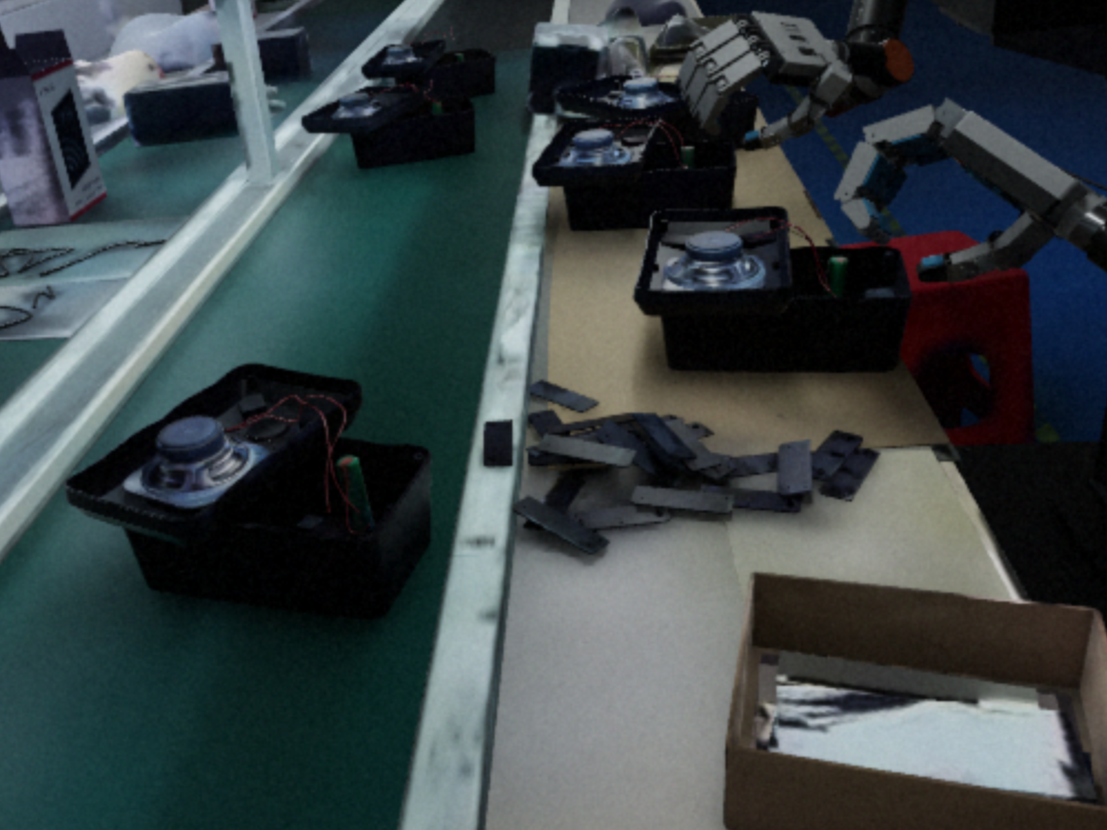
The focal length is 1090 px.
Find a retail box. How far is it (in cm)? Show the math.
Pixel: (58, 176)
Opposite edges: (11, 49), (70, 221)
Apparent span = √((70 − 11)² + (221 − 49)²) = 182 px
Real span ≈ 31.5 cm
Distance = focal length × real span / apparent span = 1090 × 31.5 / 182 = 188.7 cm
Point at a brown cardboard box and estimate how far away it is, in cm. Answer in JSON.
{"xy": [1030, 638], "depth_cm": 69.5}
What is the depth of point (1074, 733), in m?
0.64
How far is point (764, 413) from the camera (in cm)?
106.3
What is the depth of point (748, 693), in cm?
73.4
